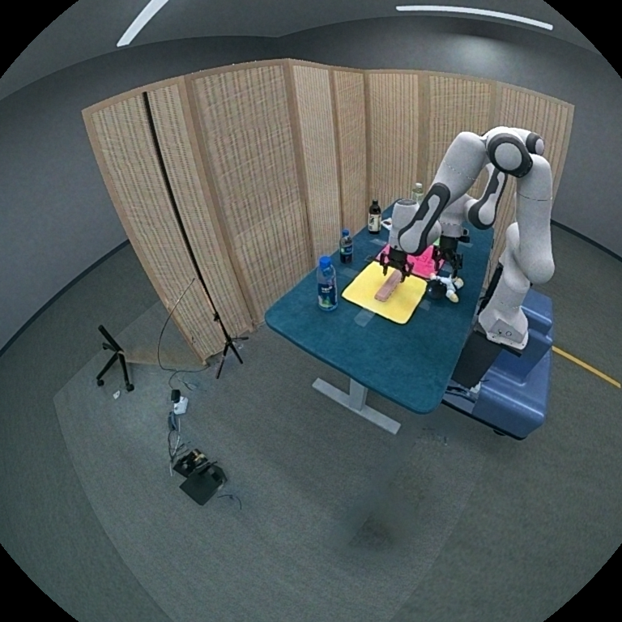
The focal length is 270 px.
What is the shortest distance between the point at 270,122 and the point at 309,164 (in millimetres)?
387

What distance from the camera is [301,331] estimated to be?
94.3 cm

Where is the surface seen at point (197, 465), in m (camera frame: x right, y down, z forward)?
(-0.645, 0.874, 1.247)

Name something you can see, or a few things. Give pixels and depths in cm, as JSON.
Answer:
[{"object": "clear blue bottle", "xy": [324, 283], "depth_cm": 91.0}, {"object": "long pink box", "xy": [381, 291], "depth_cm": 100.6}]

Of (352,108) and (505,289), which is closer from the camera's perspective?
(505,289)

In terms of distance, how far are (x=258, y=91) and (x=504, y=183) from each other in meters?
1.153

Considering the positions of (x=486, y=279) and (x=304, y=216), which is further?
(x=486, y=279)

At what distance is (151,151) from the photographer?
2.929 feet

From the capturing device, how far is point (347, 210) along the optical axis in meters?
2.154

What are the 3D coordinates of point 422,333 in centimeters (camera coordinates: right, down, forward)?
(39.2, 7.8, 88.4)

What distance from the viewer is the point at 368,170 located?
212.6 cm

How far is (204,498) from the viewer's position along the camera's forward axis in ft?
3.585

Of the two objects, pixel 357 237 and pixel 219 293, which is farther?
pixel 219 293

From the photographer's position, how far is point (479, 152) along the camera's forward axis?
0.500 m

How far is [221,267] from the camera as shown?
4.926 feet

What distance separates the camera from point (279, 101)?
105.6 centimetres

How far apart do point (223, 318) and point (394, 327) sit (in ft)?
3.853

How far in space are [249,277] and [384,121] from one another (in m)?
1.632
